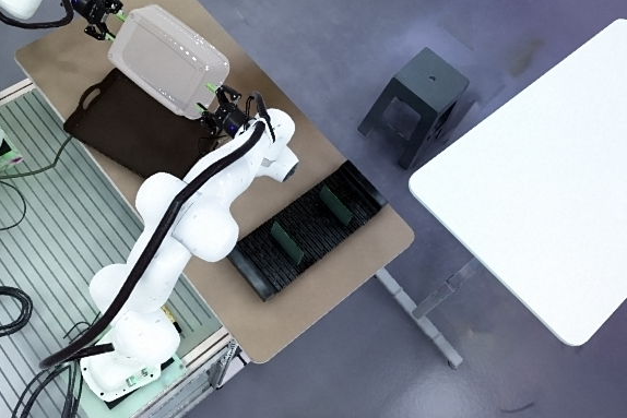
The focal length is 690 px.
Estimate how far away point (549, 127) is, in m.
2.29
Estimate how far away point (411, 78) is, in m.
2.95
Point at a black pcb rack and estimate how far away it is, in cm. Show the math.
Location: (253, 249)
Opposite edges: (288, 206), (326, 254)
Span in pixels = sqrt((326 - 288)**2 + (254 - 206)**2) = 61 px
True span ~ 17.8 cm
Depth = focal length * true span / span in pixels = 690 * 17.8 / 61 = 201.3 cm
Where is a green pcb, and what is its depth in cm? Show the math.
Location: (283, 237)
Opposite edges: (272, 227), (301, 259)
Span in pixels = sqrt((301 - 272)**2 + (259 - 227)**2) = 43 px
True span ~ 11.9 cm
Depth = focal length * true span / span in pixels = 690 * 11.9 / 43 = 191.0 cm
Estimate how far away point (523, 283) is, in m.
1.99
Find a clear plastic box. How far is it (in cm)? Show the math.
Location: (143, 44)
Opposite edges: (145, 91), (192, 29)
Span in pixels = sqrt((192 - 145)**2 + (91 - 29)**2) = 78 px
True span ~ 22.3 cm
Depth = focal length * true span / span in pixels = 690 * 22.3 / 78 = 197.3 cm
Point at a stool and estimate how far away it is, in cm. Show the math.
Location: (434, 98)
Opposite edges: (392, 137), (449, 64)
Span in pixels = sqrt((449 - 392)**2 + (137 - 64)**2) = 93 px
True span ~ 41.5 cm
Depth = focal length * true span / span in pixels = 690 * 41.5 / 93 = 307.9 cm
